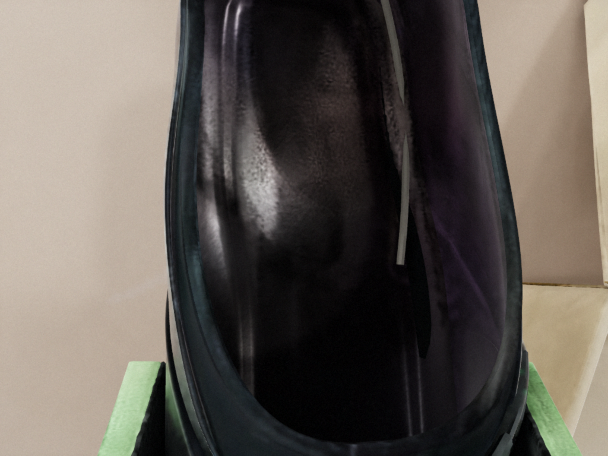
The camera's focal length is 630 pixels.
**Question:** Estimate depth: point <415, 438>.
(A) 97 mm
(B) 171 mm
**Answer:** A

**Question:** Which is the more faraway one, point <214, 353> or point <117, 105>?
(A) point <214, 353>
(B) point <117, 105>
**Answer:** B

**Question:** Who's farther from the camera here, point <455, 423> or point <22, 312>?
(A) point <22, 312>
(B) point <455, 423>
**Answer:** A

